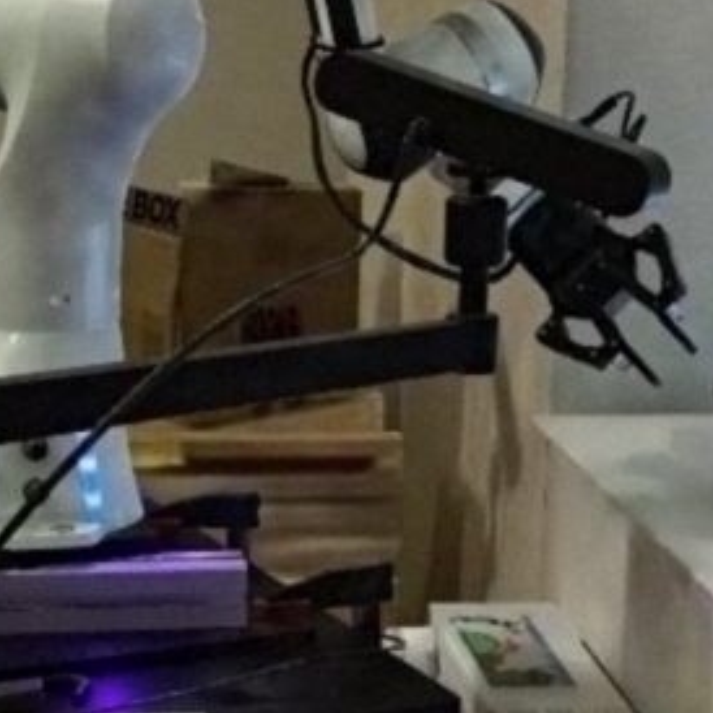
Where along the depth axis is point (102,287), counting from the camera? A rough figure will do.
1.4 m.
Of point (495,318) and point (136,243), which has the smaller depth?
Point (495,318).
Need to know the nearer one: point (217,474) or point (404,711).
Point (404,711).
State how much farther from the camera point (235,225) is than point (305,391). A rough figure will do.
2.0 m.
